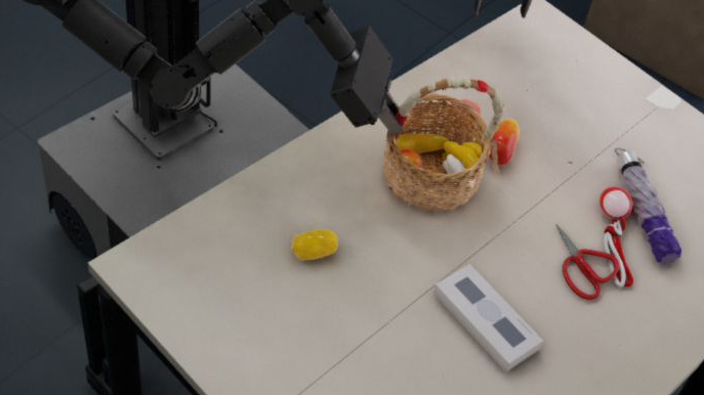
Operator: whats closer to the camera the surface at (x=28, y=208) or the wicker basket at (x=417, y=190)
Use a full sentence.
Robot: Checking the surface at (x=28, y=208) against the wicker basket at (x=417, y=190), the one with less depth is the wicker basket at (x=417, y=190).
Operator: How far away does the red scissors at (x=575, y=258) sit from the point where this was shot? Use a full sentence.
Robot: The red scissors at (x=575, y=258) are at a depth of 2.00 meters.
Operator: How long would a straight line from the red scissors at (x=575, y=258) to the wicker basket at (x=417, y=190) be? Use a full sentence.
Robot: The Euclidean distance from the red scissors at (x=575, y=258) to the wicker basket at (x=417, y=190) measures 0.31 meters.
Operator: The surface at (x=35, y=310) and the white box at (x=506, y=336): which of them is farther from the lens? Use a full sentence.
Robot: Out of the surface at (x=35, y=310) and the white box at (x=506, y=336), the one further from the camera is the surface at (x=35, y=310).
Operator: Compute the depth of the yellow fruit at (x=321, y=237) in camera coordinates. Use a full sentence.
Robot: Relative to the camera, the yellow fruit at (x=321, y=237) sits at a depth of 1.92 meters.
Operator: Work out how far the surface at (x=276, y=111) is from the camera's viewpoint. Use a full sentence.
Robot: The distance from the camera to the surface at (x=276, y=111) comes out to 2.82 meters.
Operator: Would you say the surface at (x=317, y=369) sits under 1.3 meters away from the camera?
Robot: nope
